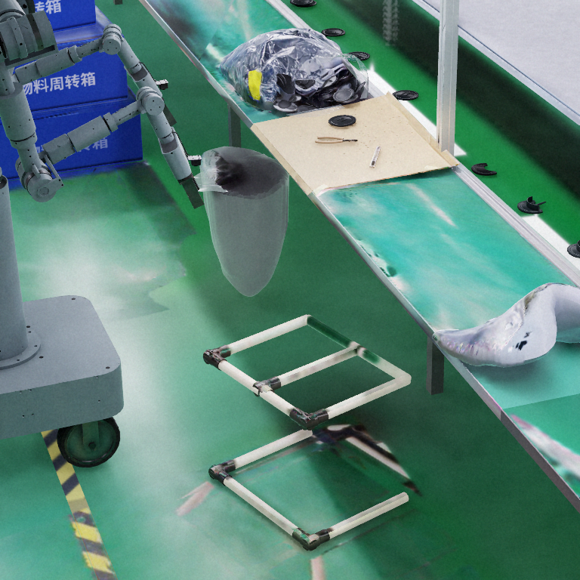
### Tell me the distance between the pipe rack at [313, 542] and point [329, 30]. (Unit: metres)
Best guess: 2.08 metres.

### Tell me the distance between the tan cardboard sheet at [330, 169] and point [522, 359]. (Unit: metres)
Best guess: 1.28 metres.

### Tell me the distance between point [353, 157] and point [15, 391]. (Unit: metres)
Best guess: 1.16 metres.

### Tell me the distance between point [461, 124] and point [90, 352]. (Unit: metres)
Best guess: 1.30 metres.

### Please tell me the depth of point [522, 359] as seen from the camera. (Unit: metres)
Point [522, 359] sits about 3.61 metres away.

### What's the depth to the pipe rack at [313, 542] in metres?
It's roughly 4.43 metres from the lens.

### Estimate depth: point [8, 422]. (Unit: metres)
Around 4.54 metres.

### What's the z-distance of point [15, 391] from the camera in metres?
4.51 metres from the camera.

